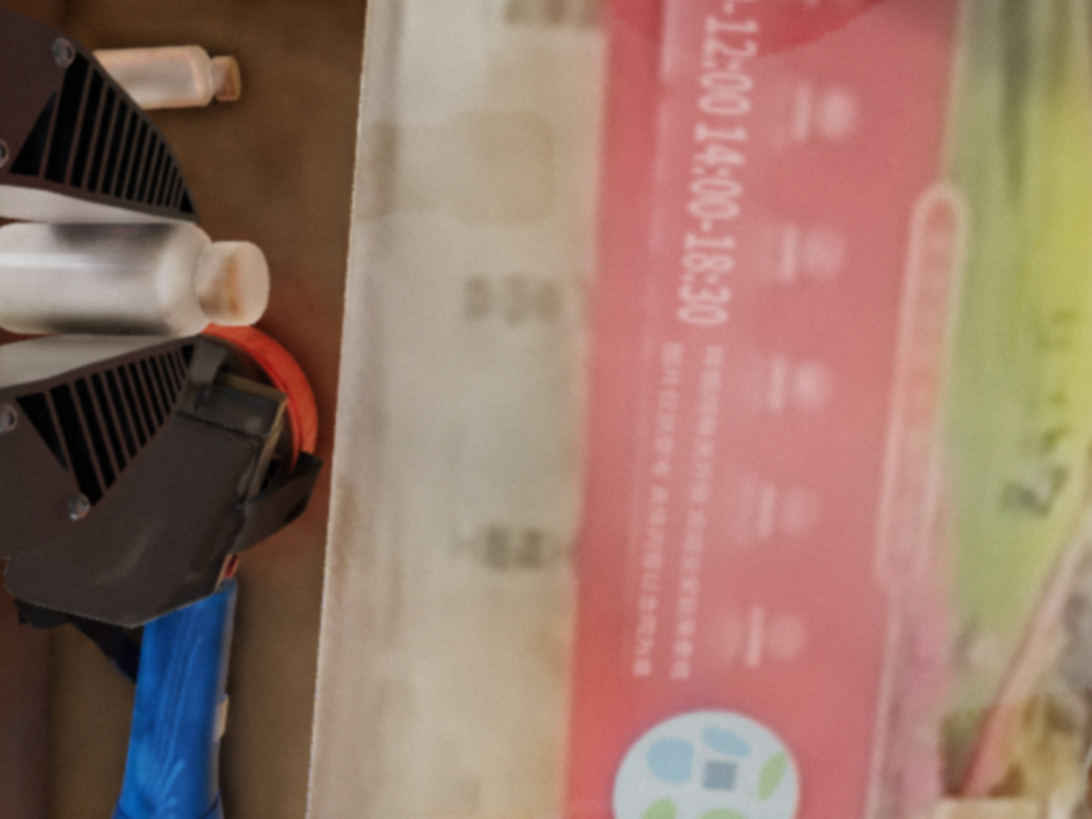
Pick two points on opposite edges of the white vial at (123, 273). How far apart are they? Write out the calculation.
True span ≈ 2.0 cm
Endpoints: (123, 223), (123, 335)
Span in pixels = 335 - 223 = 112 px
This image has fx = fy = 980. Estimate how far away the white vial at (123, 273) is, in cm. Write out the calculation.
Depth = focal length × true span / span in pixels = 980 × 2.0 / 112 = 17.5 cm
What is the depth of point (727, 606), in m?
0.23
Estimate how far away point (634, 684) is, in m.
0.24
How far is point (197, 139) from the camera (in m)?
0.36
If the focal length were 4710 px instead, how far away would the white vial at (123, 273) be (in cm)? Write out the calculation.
Depth = focal length × true span / span in pixels = 4710 × 2.0 / 112 = 84.1 cm
